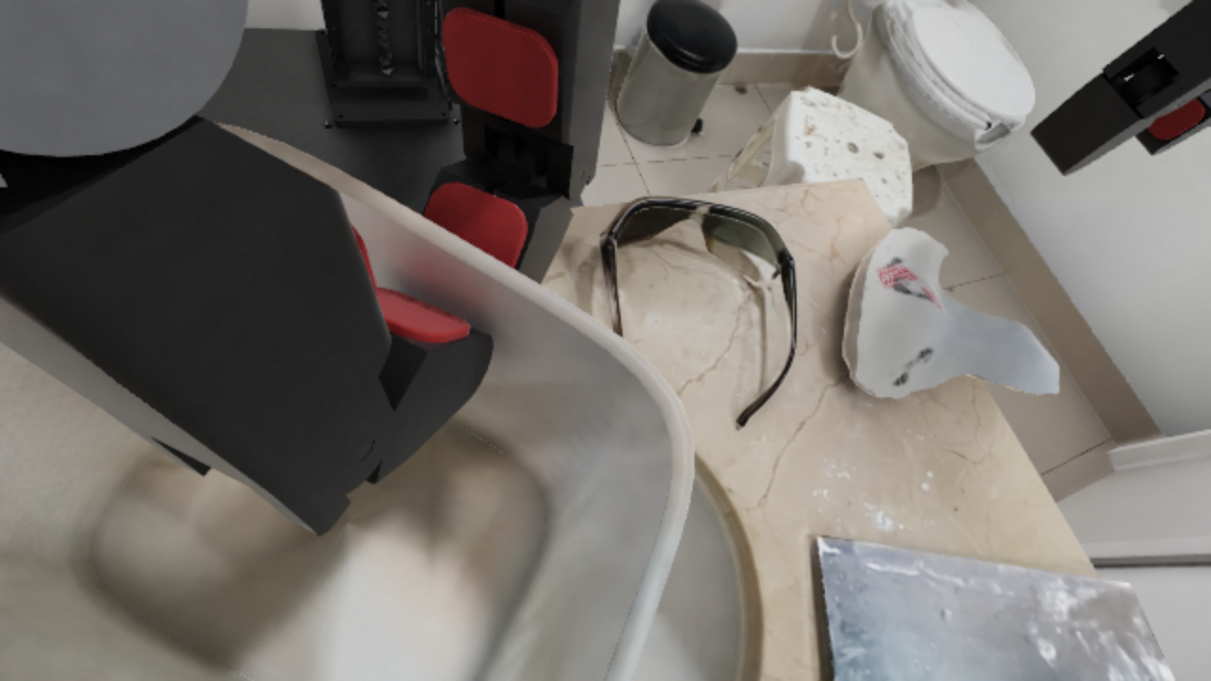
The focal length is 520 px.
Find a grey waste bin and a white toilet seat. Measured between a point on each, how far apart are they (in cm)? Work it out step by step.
Grey waste bin: at (649, 95), depth ~ 141.0 cm
White toilet seat: at (964, 110), depth ~ 131.8 cm
Difference across the image ~ 79.0 cm
Depth difference = 141.0 - 131.8 = 9.2 cm
Total distance = sqrt(difference across the image**2 + depth difference**2) = sqrt(79.0**2 + 9.2**2) = 79.5 cm
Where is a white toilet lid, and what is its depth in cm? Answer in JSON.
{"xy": [962, 29], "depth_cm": 141.8}
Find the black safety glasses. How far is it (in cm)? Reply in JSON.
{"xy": [763, 256], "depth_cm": 37.7}
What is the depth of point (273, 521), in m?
0.20
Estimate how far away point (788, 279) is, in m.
0.36
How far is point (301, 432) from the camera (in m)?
0.09
